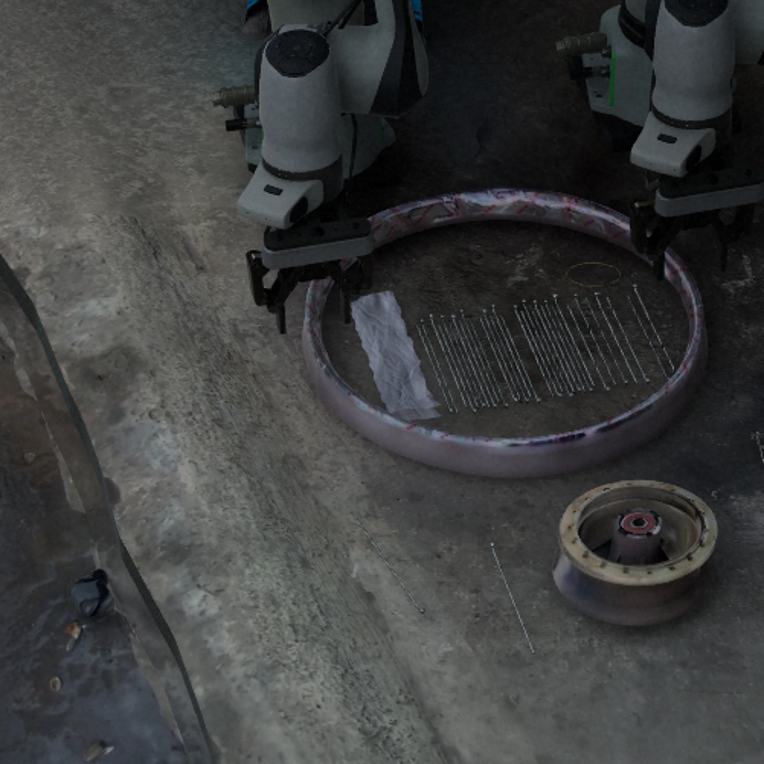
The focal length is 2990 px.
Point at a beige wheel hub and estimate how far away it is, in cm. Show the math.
Pixel: (618, 537)
Opposite edges: (558, 538), (710, 566)
Apparent size = √((710 − 558)² + (566 − 538)²) = 155 px
True size ≈ 16.7 cm
Depth = focal length × true size ÷ apparent size = 2990 × 16.7 ÷ 155 = 322.1 cm
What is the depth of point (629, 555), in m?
3.09
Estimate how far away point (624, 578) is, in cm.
303.8
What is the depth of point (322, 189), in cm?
322.7
